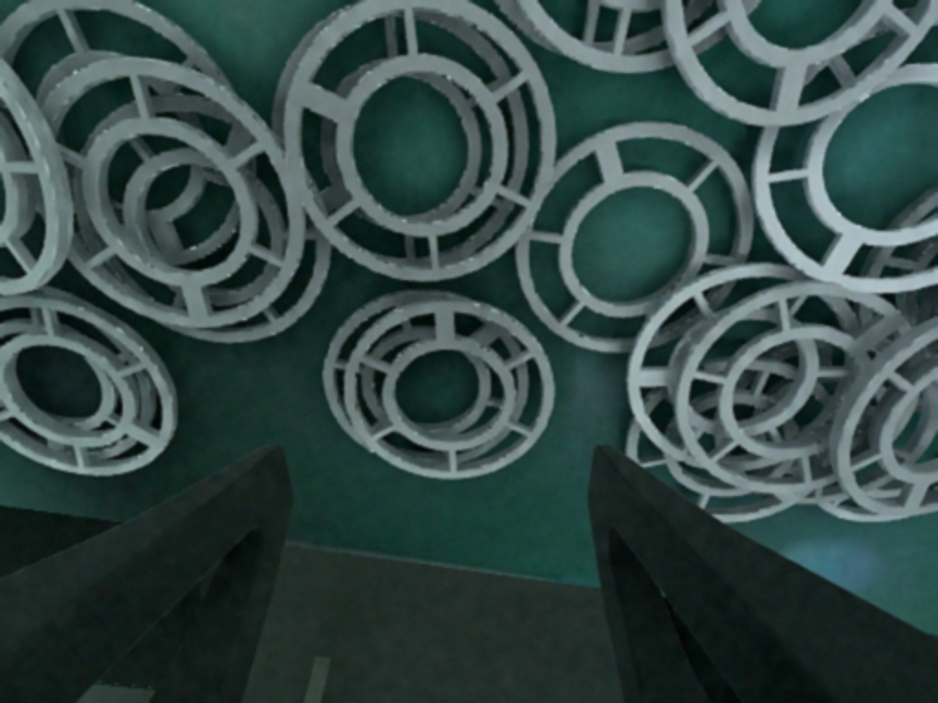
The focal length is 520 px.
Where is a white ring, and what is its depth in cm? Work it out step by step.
Location: (442, 310)
Edges: (348, 362), (551, 413)
Size in the image = sqrt((551 - 348)**2 + (413 - 362)**2) = 209 px
True size ~ 5.2 cm
Distance = focal length * true size / size in the image = 520 * 5.2 / 209 = 12.9 cm
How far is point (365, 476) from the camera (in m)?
0.153
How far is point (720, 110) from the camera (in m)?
0.095
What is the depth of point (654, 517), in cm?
6.6
